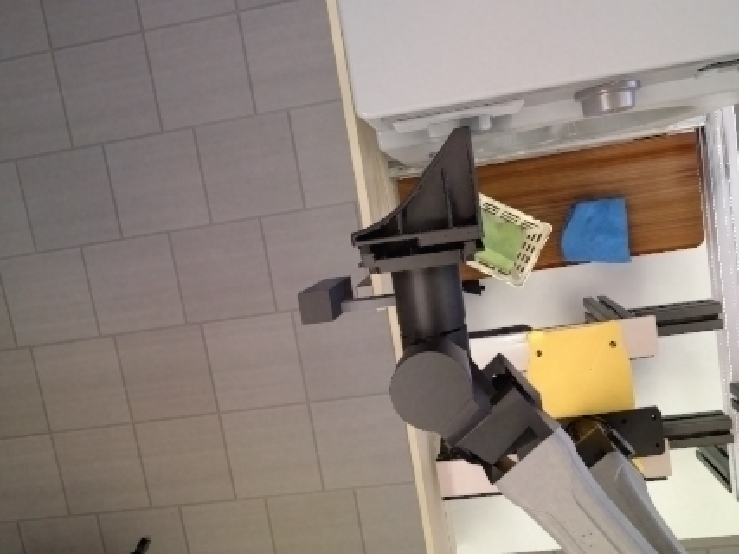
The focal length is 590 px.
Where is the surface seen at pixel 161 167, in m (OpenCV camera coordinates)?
(-0.650, -0.345, 1.882)

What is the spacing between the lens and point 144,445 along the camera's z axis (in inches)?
79.72

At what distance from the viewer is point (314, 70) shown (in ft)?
5.82

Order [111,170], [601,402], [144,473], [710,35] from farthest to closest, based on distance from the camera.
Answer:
[144,473], [111,170], [601,402], [710,35]

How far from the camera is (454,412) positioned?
405mm

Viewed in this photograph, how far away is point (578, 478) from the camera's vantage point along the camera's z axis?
17.40 inches

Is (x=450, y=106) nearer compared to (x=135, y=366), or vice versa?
(x=450, y=106)

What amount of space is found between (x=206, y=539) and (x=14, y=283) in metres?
1.07

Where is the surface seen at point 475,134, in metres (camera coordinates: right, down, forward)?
(0.093, -0.126, 0.518)

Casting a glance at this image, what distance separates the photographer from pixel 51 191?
1947mm

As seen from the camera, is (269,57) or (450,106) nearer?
(450,106)

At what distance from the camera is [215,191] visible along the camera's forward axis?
1.87 meters

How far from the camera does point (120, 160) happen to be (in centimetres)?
189.9

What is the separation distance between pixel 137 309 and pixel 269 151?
0.68 m

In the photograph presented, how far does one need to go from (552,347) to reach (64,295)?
1.73 metres

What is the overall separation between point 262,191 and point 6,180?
855 mm

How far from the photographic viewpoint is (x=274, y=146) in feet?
5.98
